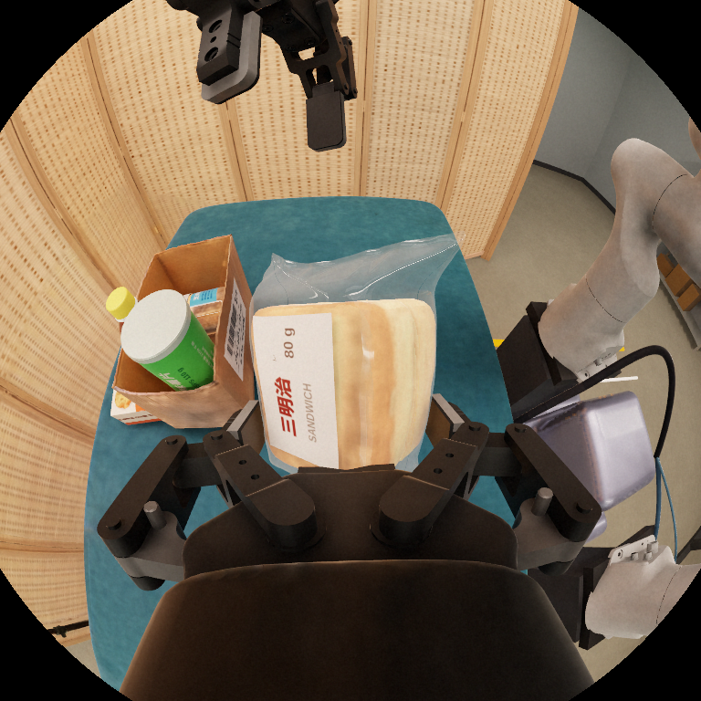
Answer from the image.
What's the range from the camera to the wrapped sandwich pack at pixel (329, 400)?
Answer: about 10.6 cm
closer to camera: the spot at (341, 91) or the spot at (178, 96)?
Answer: the spot at (341, 91)
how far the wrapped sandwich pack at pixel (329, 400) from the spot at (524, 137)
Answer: about 155.7 cm
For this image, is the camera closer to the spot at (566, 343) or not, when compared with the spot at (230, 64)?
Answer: no
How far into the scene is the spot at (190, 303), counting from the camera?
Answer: about 38.6 cm
